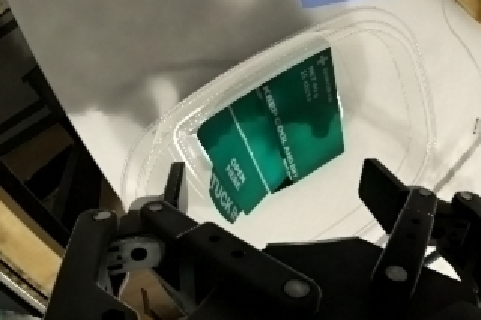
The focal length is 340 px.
For alignment with point (472, 108), the direction of travel is right.
Moving straight along its axis, the tool tip reaches the level of point (472, 108) after 8.6 cm.
